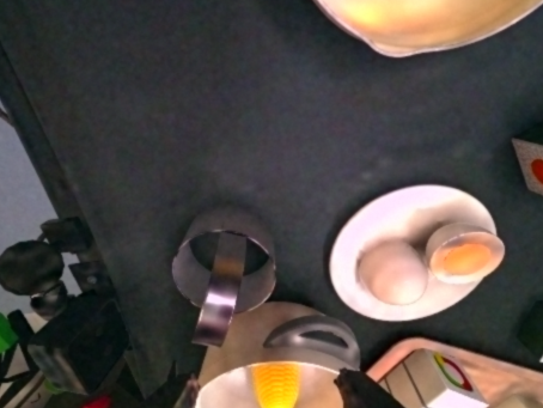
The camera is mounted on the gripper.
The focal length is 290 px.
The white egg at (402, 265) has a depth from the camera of 16.6 centimeters.
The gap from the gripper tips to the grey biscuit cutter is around 4.0 centimeters.
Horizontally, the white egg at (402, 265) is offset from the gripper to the right.
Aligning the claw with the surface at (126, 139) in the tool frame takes 7.6 centimeters to the left and 6.6 centimeters up.
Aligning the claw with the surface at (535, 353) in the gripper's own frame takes 19.4 centimeters to the right and 8.0 centimeters down.
